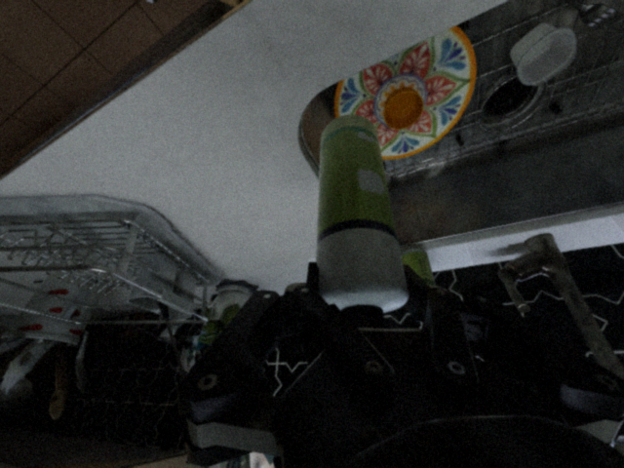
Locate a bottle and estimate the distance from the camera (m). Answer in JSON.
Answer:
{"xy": [349, 162], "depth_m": 0.183}

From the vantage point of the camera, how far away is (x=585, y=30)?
1.213 feet

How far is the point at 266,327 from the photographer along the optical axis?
113 mm

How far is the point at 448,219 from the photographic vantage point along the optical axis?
0.532 metres

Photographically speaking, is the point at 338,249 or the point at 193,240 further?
the point at 193,240

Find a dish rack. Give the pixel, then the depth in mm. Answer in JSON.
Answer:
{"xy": [131, 241], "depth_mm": 424}

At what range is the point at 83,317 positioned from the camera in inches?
27.52

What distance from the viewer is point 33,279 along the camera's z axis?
769 mm

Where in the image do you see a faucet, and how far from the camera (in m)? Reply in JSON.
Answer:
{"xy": [543, 251], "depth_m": 0.434}

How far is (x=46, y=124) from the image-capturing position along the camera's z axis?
1.354 meters

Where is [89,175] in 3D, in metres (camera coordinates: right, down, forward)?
(-0.341, -0.090, 0.382)

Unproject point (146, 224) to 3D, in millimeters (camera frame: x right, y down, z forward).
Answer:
(-323, -17, 482)

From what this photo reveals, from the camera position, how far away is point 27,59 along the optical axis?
109.4 centimetres

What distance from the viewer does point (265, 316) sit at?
0.104m

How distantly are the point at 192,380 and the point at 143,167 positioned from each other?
0.388 meters

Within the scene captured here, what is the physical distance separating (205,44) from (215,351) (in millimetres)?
274

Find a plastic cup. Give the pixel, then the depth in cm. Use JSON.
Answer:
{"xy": [527, 57], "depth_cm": 34.2}

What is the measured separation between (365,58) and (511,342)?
25.9cm

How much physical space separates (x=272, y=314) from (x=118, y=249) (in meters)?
0.408

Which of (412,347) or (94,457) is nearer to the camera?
(412,347)

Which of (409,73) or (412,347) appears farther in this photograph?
(409,73)
